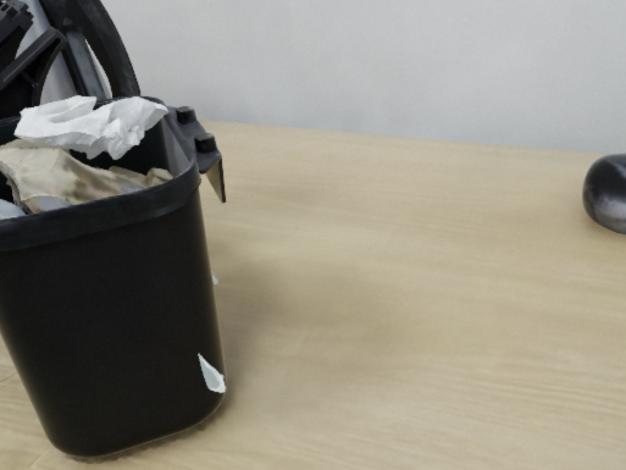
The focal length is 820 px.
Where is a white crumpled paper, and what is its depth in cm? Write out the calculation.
Position in the image: (83, 126)
Edge pixels: (17, 125), (148, 128)
Span in the image = sqrt((148 - 17)^2 + (128 - 125)^2) = 131 px
True span: about 8.0 cm
Distance = focal length * true span / span in the image = 820 * 8.0 / 131 = 50.1 cm
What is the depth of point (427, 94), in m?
1.00
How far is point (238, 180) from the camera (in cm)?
85.4
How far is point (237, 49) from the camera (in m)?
1.10
